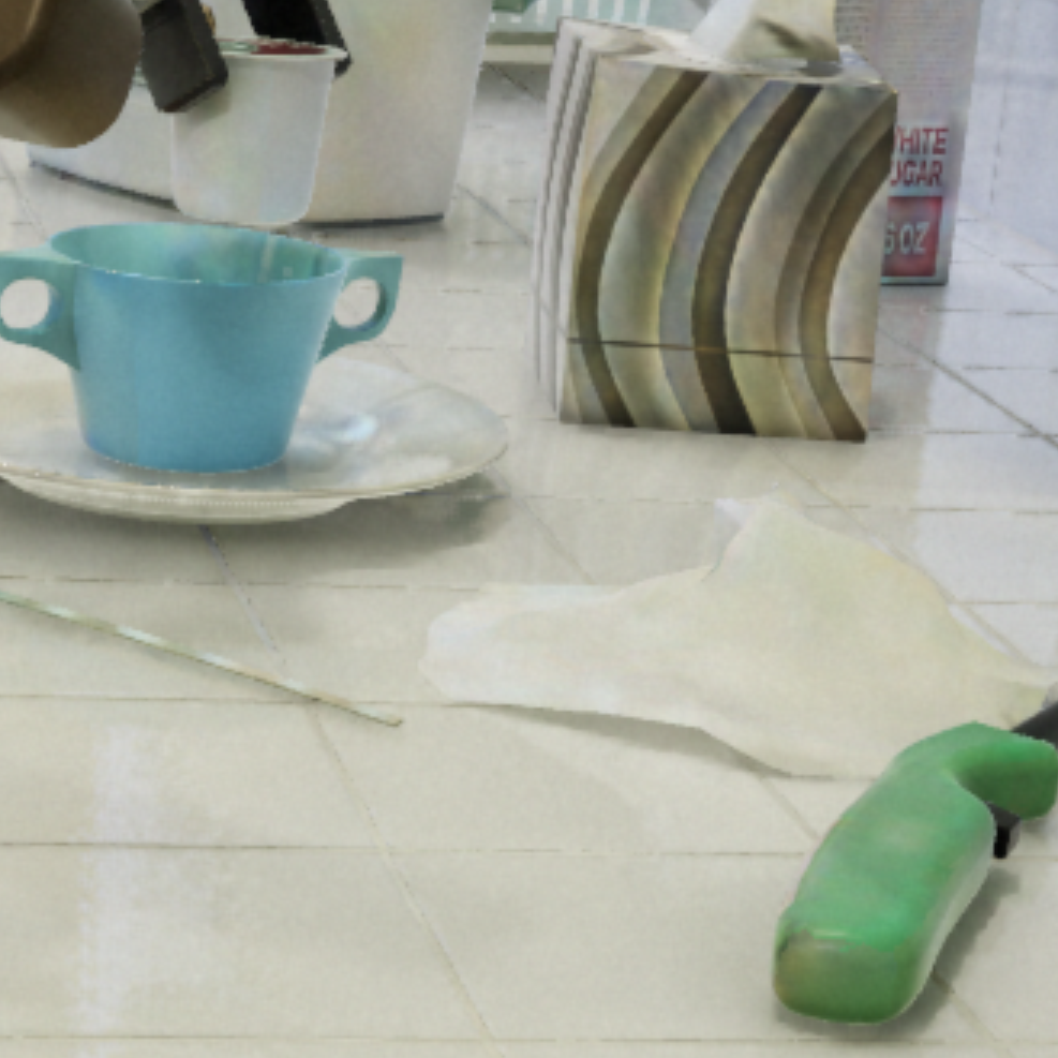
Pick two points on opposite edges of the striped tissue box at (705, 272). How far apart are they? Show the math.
Real size ≈ 13.1 cm
Edges: (691, 430), (725, 58)
Apparent size = √((725 − 691)² + (430 − 58)²) = 374 px
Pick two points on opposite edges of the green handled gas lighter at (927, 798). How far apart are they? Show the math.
Real size ≈ 3.6 cm
Edges: (885, 765), (1003, 858)
Apparent size = √((1003 − 885)² + (858 − 765)²) = 150 px
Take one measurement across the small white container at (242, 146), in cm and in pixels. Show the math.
Real size ≈ 5.2 cm
Edges: (225, 221), (270, 38)
Apparent size = √((270 − 225)² + (221 − 38)²) = 188 px
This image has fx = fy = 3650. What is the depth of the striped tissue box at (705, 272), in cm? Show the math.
Depth = focal length × real size ÷ apparent size = 3650 × 13.1 ÷ 374 = 127.8 cm
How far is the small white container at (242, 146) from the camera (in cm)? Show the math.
Depth = focal length × real size ÷ apparent size = 3650 × 5.2 ÷ 188 = 101.0 cm
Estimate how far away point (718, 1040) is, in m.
0.766
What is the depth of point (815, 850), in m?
0.821
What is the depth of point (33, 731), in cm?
92.9
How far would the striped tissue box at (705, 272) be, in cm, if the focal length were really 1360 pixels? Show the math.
Depth = focal length × real size ÷ apparent size = 1360 × 13.1 ÷ 374 = 47.6 cm
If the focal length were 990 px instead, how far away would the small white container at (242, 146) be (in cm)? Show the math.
Depth = focal length × real size ÷ apparent size = 990 × 5.2 ÷ 188 = 27.4 cm
